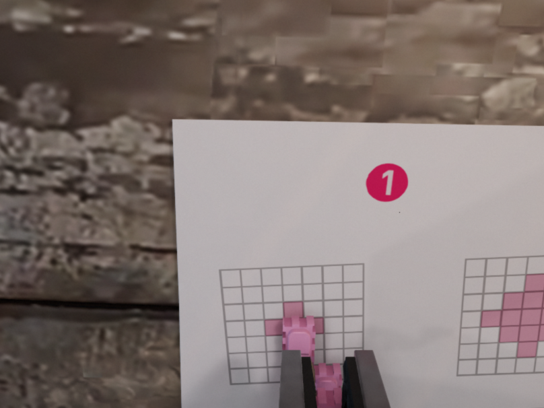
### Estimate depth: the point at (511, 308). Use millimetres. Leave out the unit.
172

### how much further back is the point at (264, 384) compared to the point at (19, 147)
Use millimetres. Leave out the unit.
25

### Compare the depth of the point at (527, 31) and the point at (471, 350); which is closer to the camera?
point at (527, 31)

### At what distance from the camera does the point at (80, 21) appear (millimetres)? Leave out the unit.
145

